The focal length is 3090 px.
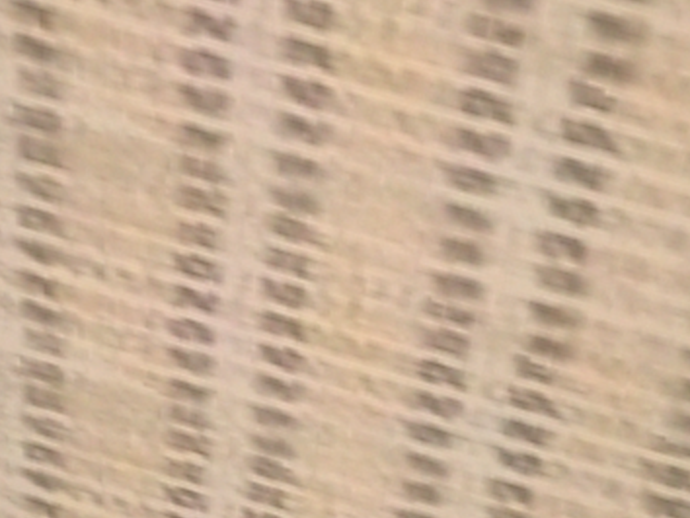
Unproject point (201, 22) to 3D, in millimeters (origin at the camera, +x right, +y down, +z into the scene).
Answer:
(-31, -51, 673)

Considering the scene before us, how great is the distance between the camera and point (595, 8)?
0.636m

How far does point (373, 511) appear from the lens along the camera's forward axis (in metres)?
0.789

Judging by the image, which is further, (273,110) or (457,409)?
(457,409)

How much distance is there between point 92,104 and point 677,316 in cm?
14.1

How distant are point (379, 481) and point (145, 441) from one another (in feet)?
0.207

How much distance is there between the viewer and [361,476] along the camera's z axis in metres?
0.779

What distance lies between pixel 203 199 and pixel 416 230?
5.1 cm

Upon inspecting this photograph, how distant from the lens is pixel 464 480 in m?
0.768

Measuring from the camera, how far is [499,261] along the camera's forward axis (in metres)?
0.703

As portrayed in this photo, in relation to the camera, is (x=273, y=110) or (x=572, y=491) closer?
(x=273, y=110)

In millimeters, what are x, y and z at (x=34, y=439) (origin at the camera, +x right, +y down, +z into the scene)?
(-81, 47, 810)

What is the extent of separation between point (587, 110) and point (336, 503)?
17.1 cm

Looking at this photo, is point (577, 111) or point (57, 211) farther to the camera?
point (57, 211)

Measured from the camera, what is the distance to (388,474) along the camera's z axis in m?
0.775

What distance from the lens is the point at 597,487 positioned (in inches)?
29.71

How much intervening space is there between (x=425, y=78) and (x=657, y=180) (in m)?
0.055

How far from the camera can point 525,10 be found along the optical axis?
2.107 feet

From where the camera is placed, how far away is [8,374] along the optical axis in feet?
2.597

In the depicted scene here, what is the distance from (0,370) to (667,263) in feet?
0.632

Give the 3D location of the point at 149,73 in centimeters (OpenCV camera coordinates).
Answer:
(-4.4, -4.1, 69.0)
